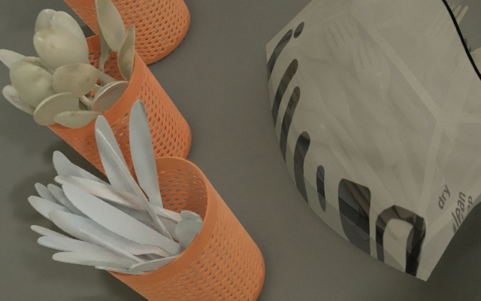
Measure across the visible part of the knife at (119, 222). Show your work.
Physical size: about 1.5 cm
Edges: (114, 233), (125, 213)
Size in pixels = sqrt((125 - 114)^2 + (233 - 213)^2) = 23 px
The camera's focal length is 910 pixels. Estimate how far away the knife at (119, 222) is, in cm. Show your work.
Distance = focal length * physical size / size in pixels = 910 * 1.5 / 23 = 59.3 cm
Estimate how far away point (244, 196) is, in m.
0.726
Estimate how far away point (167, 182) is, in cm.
66.1
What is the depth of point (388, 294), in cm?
62.8
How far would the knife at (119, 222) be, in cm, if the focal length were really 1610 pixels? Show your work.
Distance = focal length * physical size / size in pixels = 1610 * 1.5 / 23 = 105.0 cm
